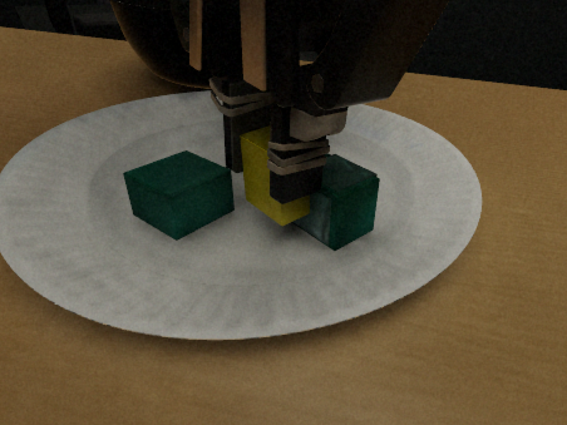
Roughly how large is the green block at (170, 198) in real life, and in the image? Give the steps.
Real size ≈ 4.8 cm
Edge pixels: (133, 212), (231, 177)
Size in the image = √((231 − 133)² + (212 − 177)²) = 104 px
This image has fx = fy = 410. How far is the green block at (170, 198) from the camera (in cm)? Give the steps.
Depth = focal length × real size / size in the image = 410 × 4.8 / 104 = 18.9 cm
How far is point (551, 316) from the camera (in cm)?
16.1
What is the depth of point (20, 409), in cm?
11.6
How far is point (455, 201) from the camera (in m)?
0.201
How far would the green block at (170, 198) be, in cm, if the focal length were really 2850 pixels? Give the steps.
Depth = focal length × real size / size in the image = 2850 × 4.8 / 104 = 131.5 cm
